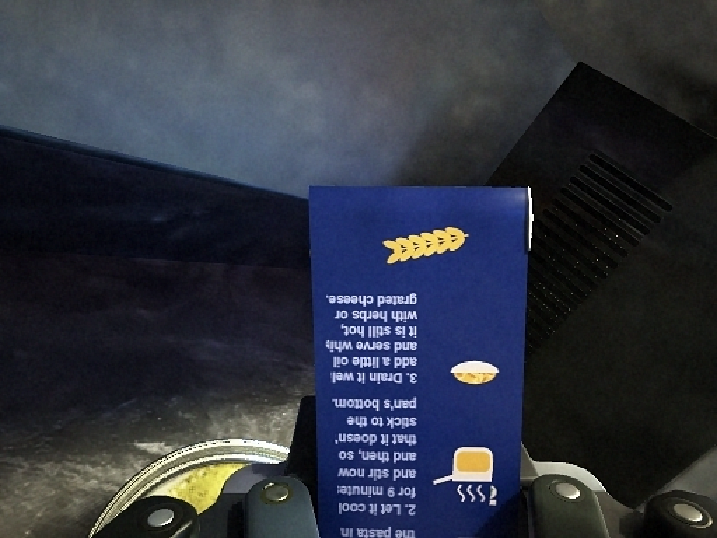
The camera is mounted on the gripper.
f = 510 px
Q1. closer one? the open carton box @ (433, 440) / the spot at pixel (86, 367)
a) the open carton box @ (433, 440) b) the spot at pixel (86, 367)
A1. a) the open carton box @ (433, 440)

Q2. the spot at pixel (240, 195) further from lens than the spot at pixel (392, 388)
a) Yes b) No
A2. a) Yes

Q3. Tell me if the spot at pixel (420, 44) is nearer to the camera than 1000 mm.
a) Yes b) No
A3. a) Yes

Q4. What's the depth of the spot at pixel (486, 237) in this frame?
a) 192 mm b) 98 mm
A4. b) 98 mm

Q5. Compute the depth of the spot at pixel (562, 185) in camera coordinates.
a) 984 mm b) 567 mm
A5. b) 567 mm

